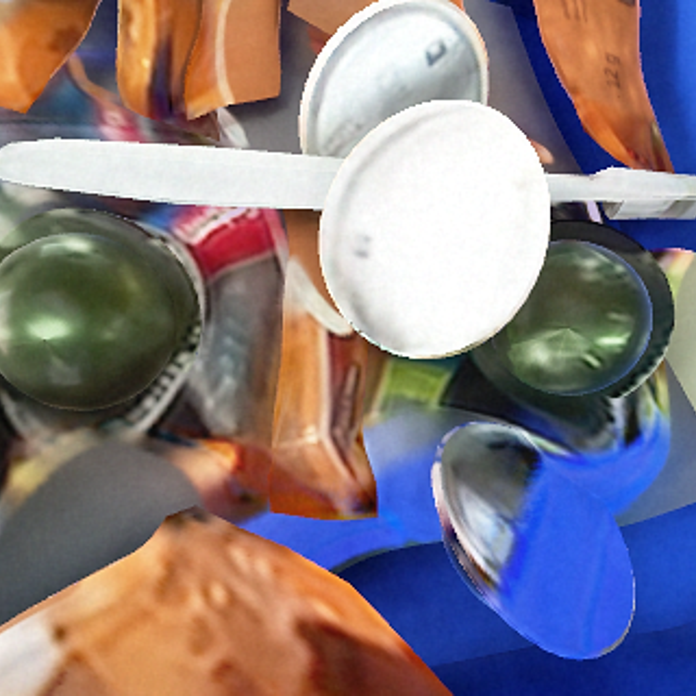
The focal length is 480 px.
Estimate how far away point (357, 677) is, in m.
0.076
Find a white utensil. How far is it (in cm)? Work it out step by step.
Position in the image: (286, 172)
Edges: (165, 202), (168, 145)
Span in the image = sqrt((168 - 165)^2 + (202 - 145)^2) = 57 px
True span: about 1.5 cm
Distance from the camera = focal length * true span / span in the image = 480 * 1.5 / 57 = 12.6 cm
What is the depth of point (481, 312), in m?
0.104
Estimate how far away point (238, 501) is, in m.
0.116
